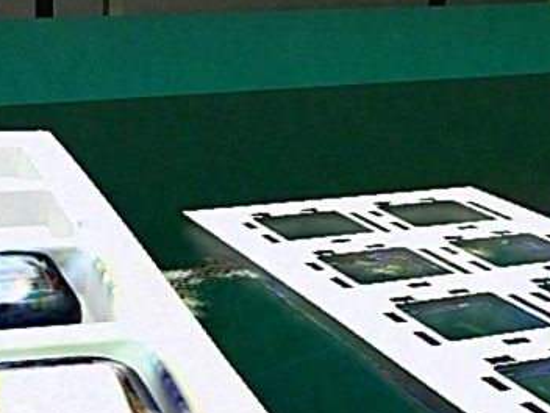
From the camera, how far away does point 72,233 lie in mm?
278

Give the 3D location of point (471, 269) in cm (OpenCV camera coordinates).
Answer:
(5.5, 1.8, 31.8)

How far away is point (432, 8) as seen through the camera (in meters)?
1.067

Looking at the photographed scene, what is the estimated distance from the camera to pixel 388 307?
0.284 meters

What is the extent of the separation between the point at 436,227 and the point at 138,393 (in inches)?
7.46

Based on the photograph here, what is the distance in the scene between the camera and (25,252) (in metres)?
0.248

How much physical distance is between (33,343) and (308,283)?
10.9cm

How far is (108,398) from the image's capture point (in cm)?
18.0

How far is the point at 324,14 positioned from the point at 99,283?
762mm

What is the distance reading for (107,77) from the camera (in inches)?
24.20

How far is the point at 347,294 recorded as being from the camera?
291 millimetres

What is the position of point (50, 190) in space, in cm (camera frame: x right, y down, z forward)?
(-6.7, -0.5, 31.0)

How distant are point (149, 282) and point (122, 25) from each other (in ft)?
2.093

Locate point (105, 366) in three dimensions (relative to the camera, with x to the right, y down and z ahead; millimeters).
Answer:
(-31, 29, 192)

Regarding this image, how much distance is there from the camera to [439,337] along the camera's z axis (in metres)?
0.268

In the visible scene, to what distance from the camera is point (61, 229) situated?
11.50 inches
